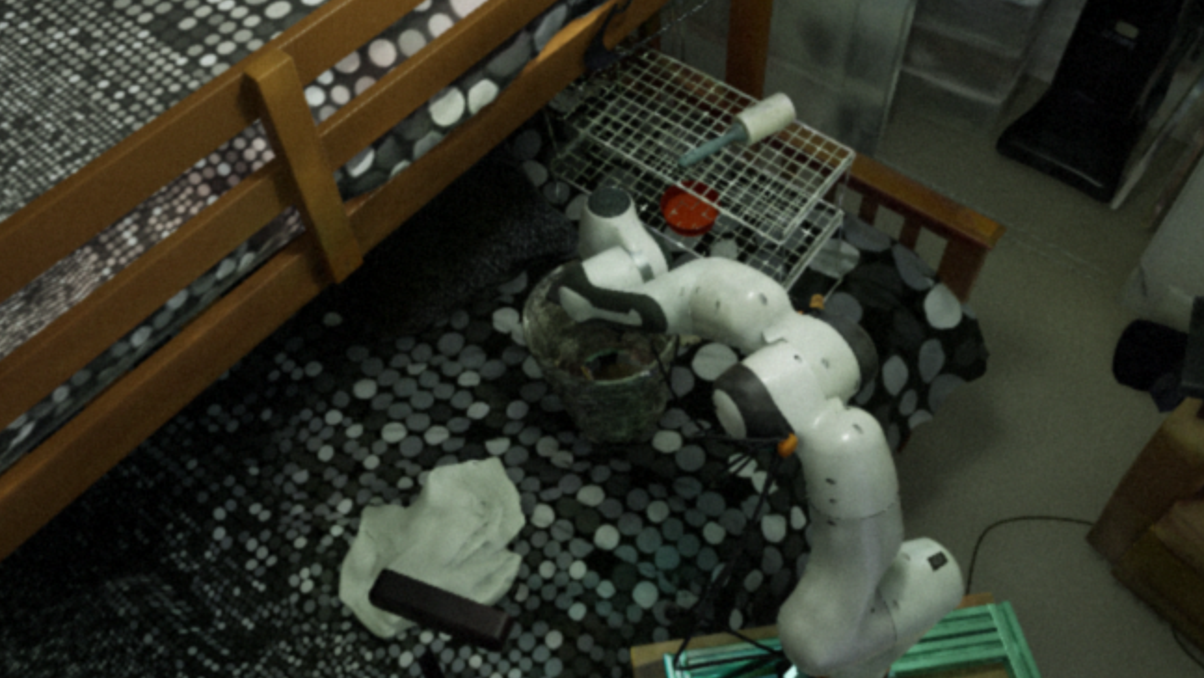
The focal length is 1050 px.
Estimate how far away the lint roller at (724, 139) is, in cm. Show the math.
True size ~ 23.5 cm
Edge pixels: (680, 163), (792, 103)
Size in the image = sqrt((792 - 680)**2 + (163 - 103)**2) = 127 px
Distance = focal length * true size / size in the image = 1050 * 23.5 / 127 = 194.3 cm
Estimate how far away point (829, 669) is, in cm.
130.7
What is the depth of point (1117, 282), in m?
3.072
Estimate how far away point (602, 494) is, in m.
1.883
